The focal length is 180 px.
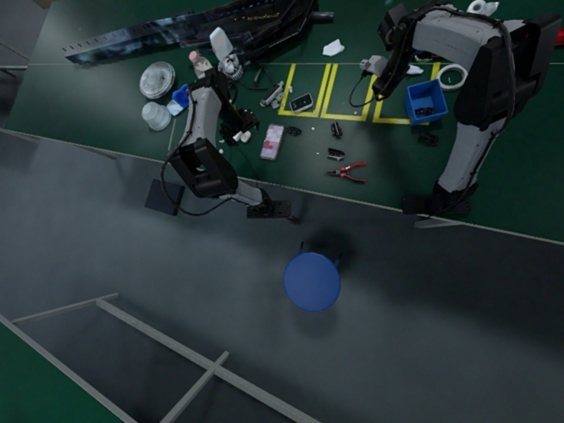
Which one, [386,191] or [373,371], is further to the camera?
[373,371]

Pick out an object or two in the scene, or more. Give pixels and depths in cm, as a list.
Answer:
- smartphone [270, 150]: 82.2 cm
- large black angular assembly [279, 24]: 80.6 cm
- blue bin [420, 98]: 68.7 cm

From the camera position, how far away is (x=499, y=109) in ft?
1.020

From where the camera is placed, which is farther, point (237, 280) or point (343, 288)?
point (237, 280)

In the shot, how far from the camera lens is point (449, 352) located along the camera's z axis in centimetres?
110.2

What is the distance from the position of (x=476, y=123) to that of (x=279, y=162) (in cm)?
61.7

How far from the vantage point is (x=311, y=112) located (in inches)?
31.74

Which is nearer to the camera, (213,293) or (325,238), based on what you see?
(325,238)

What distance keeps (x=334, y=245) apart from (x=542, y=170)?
1016 millimetres

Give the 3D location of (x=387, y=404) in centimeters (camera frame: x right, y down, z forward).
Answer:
(71.9, 130.2, 115.0)

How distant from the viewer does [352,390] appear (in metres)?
1.215

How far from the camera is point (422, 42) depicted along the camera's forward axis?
38.8 centimetres

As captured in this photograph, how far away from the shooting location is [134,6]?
4.209ft

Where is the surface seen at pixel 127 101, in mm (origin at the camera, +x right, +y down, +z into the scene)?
(-995, -711, 1162)

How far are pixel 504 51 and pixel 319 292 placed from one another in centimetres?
96.1

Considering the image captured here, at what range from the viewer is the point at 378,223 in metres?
1.323

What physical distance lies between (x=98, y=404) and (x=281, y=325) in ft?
3.491

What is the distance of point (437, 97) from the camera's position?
2.121ft
